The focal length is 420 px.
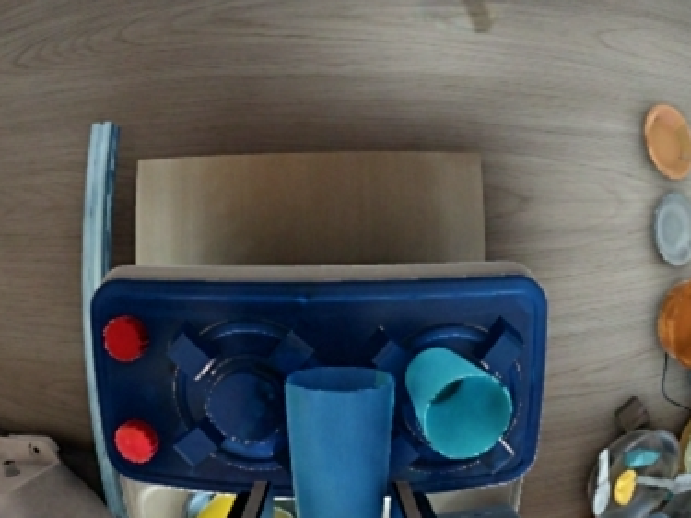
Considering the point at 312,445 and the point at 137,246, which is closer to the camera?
the point at 312,445

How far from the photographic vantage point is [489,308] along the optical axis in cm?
20.0

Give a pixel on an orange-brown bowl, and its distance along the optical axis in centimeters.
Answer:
[688, 341], 32.0 centimeters

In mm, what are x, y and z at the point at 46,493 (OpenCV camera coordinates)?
(-247, 206, 252)

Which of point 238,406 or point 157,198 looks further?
point 157,198

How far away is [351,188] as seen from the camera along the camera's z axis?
1.011ft

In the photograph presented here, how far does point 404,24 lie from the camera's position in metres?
0.311

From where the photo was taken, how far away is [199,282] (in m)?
0.195

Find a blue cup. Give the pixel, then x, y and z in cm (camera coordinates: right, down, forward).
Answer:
(352, 432), at (0.3, 6.5, 14.7)

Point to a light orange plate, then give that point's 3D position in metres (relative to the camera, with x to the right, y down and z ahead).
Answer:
(675,155), at (0.330, -0.093, 0.317)

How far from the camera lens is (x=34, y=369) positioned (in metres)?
0.308

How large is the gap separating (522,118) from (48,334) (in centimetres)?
45.6

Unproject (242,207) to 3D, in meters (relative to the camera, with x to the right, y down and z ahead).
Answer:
(-0.078, -0.038, 0.306)

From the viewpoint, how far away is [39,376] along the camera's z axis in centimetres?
30.8

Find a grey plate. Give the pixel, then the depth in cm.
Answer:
[669, 236], 31.7 cm

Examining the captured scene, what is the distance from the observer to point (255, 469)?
0.194 metres

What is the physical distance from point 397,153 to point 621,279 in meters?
0.232

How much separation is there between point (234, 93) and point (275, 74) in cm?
3.6

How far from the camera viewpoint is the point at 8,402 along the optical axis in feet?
1.007

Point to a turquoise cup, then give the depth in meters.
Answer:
[461,408], 0.165 meters

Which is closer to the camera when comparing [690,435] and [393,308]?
[393,308]

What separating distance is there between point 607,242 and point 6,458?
0.601 metres
